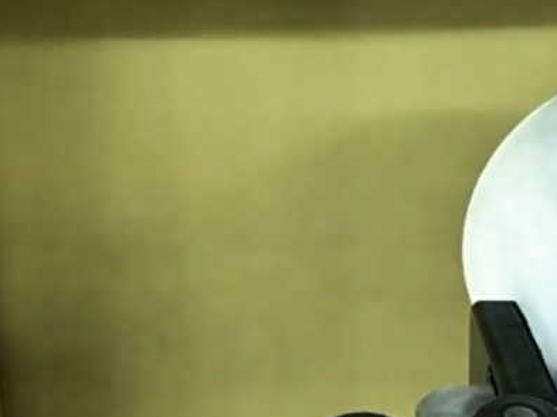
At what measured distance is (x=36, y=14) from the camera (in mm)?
254

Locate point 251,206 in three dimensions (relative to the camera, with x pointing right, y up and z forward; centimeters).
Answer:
(-0.7, 0.1, 26.7)

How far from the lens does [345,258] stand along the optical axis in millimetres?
271

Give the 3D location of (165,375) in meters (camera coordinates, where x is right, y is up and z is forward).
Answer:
(-0.033, -0.048, 0.282)

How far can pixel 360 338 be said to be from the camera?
0.911 ft

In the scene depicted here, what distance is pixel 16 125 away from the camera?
26.2 cm

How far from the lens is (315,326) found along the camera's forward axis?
277 millimetres

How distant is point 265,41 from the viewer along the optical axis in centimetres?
25.5

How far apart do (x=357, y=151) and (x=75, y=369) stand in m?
0.102

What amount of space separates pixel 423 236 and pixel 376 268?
0.051 ft

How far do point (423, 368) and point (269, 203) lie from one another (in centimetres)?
6.5

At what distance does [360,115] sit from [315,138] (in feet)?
0.043

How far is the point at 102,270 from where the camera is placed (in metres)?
0.274

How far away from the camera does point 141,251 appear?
0.272m

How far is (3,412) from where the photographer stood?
11.30 inches

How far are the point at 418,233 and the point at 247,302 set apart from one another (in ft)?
0.168

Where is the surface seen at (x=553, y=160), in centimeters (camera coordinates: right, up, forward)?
(5.0, 0.9, 18.1)

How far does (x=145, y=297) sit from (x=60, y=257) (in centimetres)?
2.6
